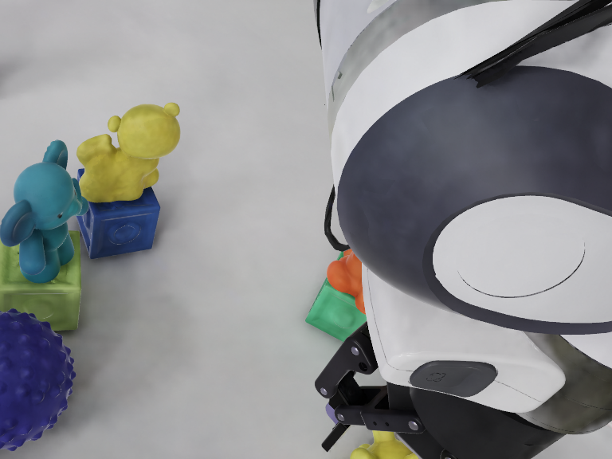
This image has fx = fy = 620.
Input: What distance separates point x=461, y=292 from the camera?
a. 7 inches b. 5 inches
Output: a
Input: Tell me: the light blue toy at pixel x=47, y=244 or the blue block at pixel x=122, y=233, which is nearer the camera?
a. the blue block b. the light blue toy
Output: b
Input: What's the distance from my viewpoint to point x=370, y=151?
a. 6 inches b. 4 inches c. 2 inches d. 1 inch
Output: a
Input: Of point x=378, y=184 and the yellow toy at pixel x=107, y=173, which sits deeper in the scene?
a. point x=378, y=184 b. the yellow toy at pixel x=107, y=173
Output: b
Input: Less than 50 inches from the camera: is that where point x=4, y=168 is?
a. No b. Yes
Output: b
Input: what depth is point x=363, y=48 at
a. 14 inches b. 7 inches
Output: b
